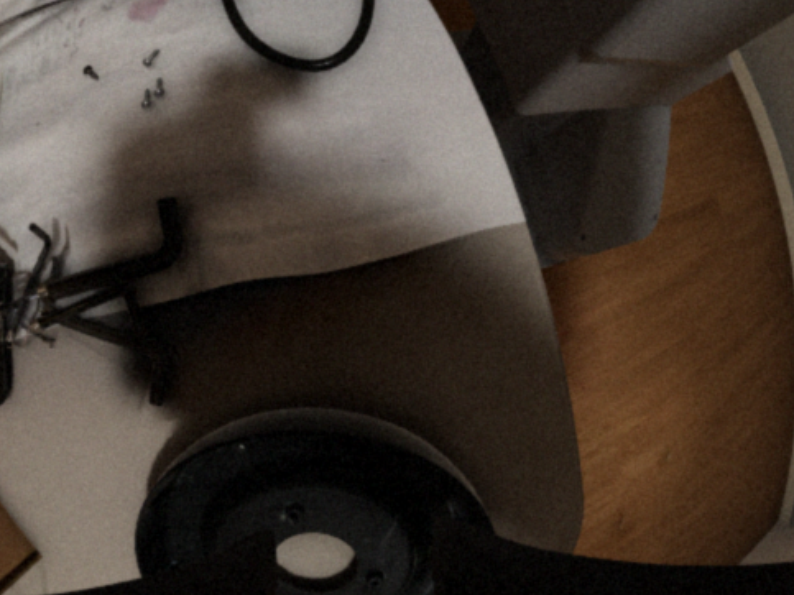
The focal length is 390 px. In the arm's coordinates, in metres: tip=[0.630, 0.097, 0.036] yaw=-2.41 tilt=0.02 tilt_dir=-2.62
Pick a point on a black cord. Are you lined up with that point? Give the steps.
Black cord: pixel (309, 66)
Spot straight below the gripper: (347, 433)
Gap right in the picture ~ -0.015 m
Gap up in the picture ~ 0.152 m
Picture right, in the arm's axes = (cos(yaw), sin(yaw)) = (cos(-2.41), sin(-2.41)) = (-0.744, -0.668)
Picture up, in the arm's axes = (-sin(yaw), cos(yaw)) = (0.668, -0.744)
Move = gap right * picture right + gap up * picture up = -0.015 * (-0.744, -0.668) + 0.152 * (0.668, -0.744) = (0.113, -0.103) m
New position = tip + move = (0.630, 0.097) + (0.113, -0.103) = (0.743, -0.006) m
Length of the move = sqrt(0.113**2 + (-0.103)**2) = 0.153 m
Lined up (within 0.02 m)? 0.153 >= 0.02, so no
